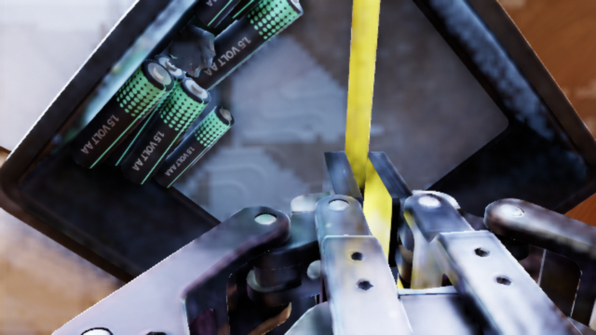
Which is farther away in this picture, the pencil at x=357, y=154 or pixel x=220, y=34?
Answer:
Pixel x=220, y=34.
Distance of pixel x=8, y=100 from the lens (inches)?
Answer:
8 inches.
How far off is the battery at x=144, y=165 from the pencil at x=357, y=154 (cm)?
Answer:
10 centimetres.
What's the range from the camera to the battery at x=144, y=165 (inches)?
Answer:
9 inches.
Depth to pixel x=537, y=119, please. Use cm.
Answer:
20 centimetres.
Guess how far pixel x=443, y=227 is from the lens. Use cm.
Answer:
11 centimetres.
